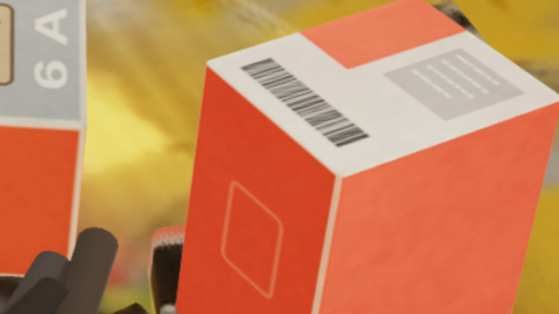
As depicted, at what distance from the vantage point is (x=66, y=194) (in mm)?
691

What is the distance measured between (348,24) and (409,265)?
54 millimetres

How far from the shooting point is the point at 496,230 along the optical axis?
660mm

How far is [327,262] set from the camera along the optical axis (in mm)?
633

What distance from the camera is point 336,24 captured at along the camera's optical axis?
651 millimetres

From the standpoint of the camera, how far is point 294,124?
0.63 m

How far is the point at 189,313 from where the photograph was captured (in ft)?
2.24

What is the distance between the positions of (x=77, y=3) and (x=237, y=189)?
8.4cm

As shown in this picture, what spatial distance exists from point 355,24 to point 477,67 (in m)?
0.03

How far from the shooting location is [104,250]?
66.0cm

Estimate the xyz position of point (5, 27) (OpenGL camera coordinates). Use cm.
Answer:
(-6.4, 3.0, -69.8)

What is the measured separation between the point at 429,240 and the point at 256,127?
0.05 meters

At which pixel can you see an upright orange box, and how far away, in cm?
(337, 148), 62.2 cm

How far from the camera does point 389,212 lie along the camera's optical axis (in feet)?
2.08

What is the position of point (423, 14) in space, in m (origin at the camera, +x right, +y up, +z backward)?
(0.031, 0.031, -0.657)
